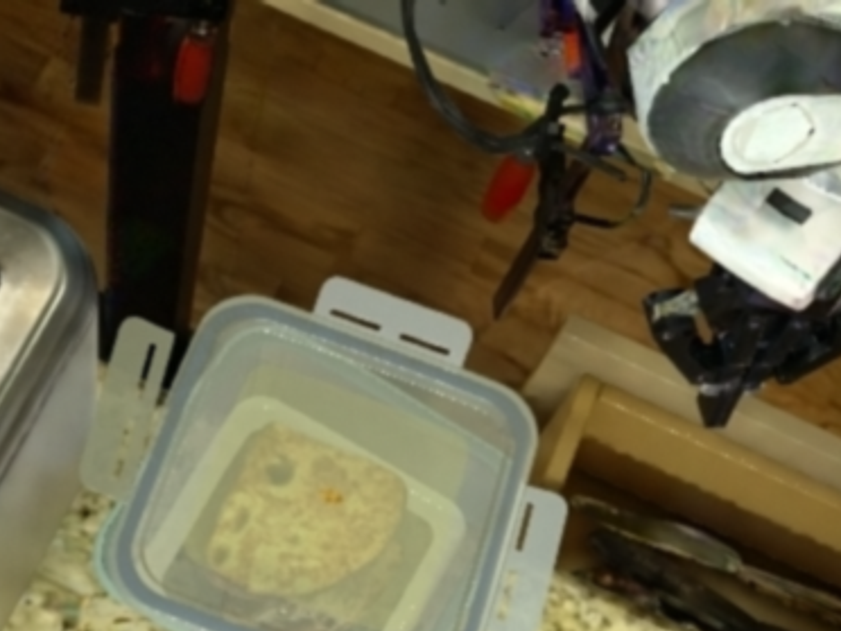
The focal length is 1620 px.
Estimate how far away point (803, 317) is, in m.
0.846
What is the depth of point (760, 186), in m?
0.742
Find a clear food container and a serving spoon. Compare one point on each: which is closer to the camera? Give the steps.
Clear food container: at (410, 609), depth ≈ 75.7 cm
Serving spoon: at (692, 598), depth ≈ 102.4 cm
Comparison: 75.7 < 102.4
Closer: clear food container
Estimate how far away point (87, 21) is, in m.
1.100
